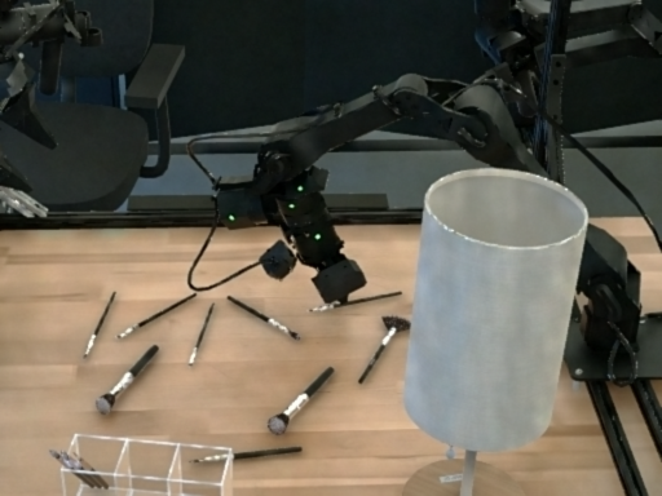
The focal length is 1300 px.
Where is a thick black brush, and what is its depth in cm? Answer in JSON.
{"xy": [106, 402], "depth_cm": 158.9}
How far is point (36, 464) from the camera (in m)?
1.52
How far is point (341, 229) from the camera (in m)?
1.97
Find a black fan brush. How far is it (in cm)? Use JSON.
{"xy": [395, 323], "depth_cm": 176.0}
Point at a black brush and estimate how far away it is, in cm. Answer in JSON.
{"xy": [269, 454], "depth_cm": 154.1}
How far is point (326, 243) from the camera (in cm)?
170.2
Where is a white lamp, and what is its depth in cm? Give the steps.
Position in the image: (495, 224)
Endpoints: (411, 327), (564, 344)
Apparent size = √((564 - 411)² + (344 - 327)²) = 154 px
Real size ≈ 15.2 cm
Distance = focal length × real size / apparent size = 1300 × 15.2 / 154 = 128.3 cm
